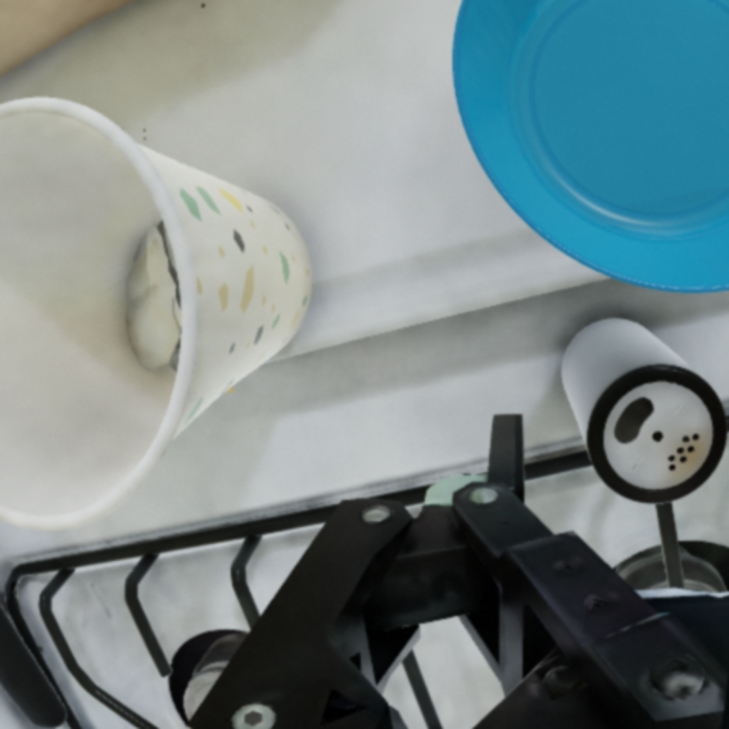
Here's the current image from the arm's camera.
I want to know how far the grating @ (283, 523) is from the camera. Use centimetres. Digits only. 29.9
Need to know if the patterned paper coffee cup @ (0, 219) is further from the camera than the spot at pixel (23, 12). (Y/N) N
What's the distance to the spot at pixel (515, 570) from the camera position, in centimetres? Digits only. 9.4
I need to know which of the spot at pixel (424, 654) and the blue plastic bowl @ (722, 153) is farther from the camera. spot at pixel (424, 654)
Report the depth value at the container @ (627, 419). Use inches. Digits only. 6.8
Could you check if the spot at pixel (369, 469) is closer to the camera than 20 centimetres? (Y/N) N
